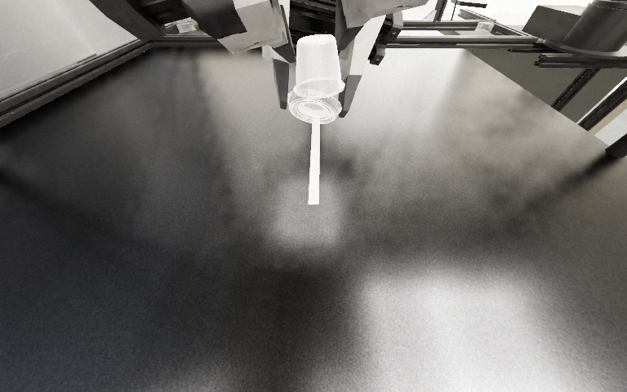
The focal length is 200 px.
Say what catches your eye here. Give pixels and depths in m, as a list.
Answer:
- clear plastic cup (325, 70): 0.147 m

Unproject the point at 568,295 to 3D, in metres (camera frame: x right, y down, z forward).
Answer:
(0.162, 0.063, 0.128)

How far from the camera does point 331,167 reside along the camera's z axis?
0.205 m

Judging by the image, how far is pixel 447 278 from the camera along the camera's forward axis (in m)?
0.134

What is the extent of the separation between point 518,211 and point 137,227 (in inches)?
12.41

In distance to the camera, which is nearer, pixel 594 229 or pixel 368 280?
pixel 368 280

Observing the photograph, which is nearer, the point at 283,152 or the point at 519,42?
the point at 283,152

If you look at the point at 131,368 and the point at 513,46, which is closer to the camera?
the point at 131,368

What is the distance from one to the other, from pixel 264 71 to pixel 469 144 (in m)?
0.354

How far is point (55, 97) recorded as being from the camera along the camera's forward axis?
30.7cm

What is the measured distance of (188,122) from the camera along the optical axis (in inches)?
10.37

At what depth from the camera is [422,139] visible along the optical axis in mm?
236

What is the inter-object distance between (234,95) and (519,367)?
0.395 m

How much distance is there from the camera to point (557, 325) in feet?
0.385

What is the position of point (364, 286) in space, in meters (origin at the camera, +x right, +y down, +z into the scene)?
(0.034, 0.059, 0.132)

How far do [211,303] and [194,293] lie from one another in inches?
0.56

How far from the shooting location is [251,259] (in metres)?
0.144

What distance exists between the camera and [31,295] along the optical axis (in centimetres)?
13.0
